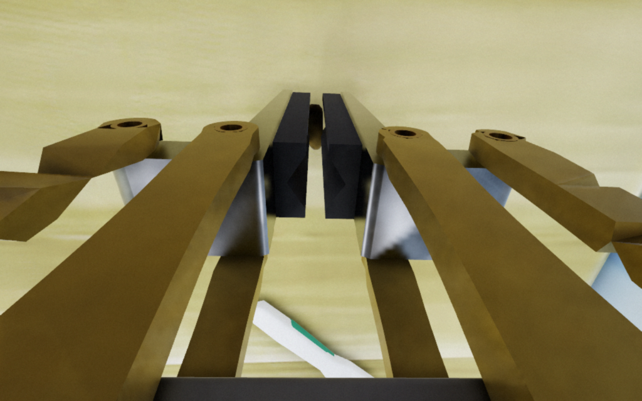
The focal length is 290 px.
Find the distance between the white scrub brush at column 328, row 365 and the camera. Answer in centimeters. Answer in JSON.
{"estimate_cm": 23.2}
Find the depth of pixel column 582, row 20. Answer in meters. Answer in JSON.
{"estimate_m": 0.144}
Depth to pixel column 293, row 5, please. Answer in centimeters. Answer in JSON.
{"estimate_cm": 13.6}
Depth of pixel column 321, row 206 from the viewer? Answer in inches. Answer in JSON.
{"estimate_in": 7.2}
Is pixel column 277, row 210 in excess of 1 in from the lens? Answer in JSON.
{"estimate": true}
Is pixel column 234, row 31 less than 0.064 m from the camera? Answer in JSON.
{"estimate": false}
